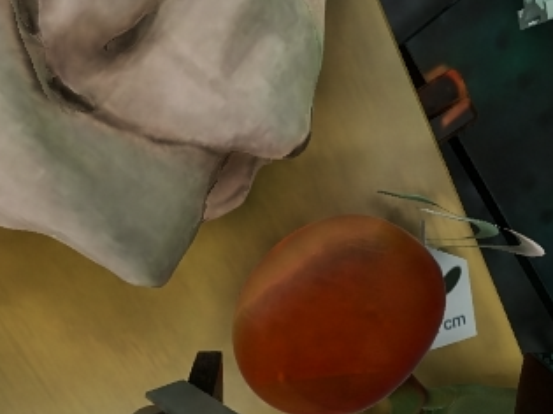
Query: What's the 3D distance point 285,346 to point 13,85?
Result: 11.1 cm
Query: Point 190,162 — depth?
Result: 17.2 cm
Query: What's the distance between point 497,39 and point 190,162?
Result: 21.4 cm
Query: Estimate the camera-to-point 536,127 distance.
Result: 32.7 cm
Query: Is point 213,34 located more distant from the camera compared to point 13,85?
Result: yes
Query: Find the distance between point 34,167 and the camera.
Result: 13.0 cm
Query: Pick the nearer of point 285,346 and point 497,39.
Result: point 285,346
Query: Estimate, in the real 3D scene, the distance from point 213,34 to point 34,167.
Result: 6.4 cm
